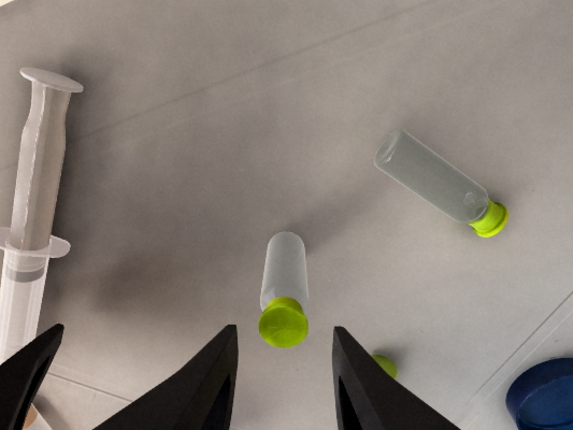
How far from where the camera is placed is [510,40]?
14.0 cm

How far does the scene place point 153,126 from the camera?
15.4cm

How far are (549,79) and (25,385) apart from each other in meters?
0.243

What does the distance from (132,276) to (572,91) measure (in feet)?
0.744

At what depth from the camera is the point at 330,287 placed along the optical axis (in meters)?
0.185

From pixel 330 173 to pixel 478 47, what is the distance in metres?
0.079

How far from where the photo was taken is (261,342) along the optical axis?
200 mm

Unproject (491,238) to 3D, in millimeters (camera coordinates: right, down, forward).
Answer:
(104, 12, 174)

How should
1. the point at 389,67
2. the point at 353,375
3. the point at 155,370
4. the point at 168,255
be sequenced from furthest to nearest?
1. the point at 155,370
2. the point at 168,255
3. the point at 389,67
4. the point at 353,375

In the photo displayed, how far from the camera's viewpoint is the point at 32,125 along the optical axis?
14.1 cm

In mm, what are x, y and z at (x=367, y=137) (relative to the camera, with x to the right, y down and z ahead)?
(37, -35, 155)

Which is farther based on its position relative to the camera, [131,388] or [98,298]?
[131,388]

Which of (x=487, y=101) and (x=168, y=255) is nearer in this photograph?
(x=487, y=101)

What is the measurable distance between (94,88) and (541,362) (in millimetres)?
280

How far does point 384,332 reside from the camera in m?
0.196

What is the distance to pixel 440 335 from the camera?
197mm

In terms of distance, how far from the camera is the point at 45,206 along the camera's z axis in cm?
15.8

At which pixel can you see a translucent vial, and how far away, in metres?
(482, 213), 0.150 metres

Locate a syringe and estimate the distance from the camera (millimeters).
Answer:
[29,276], 165 millimeters
